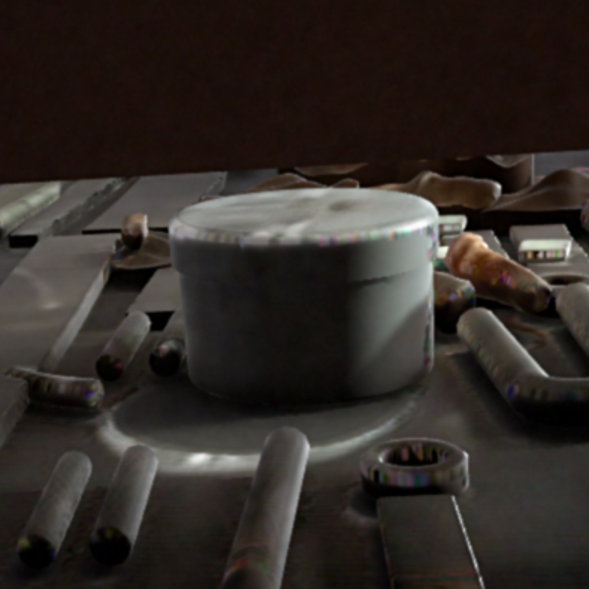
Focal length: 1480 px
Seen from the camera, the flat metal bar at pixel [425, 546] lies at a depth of eight inches.
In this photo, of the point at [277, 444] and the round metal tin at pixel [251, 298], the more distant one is the round metal tin at pixel [251, 298].
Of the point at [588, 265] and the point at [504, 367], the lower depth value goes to the point at [504, 367].
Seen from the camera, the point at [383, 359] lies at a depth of eleven inches.
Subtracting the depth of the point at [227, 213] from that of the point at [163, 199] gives eight inches.
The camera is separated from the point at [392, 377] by eleven inches.
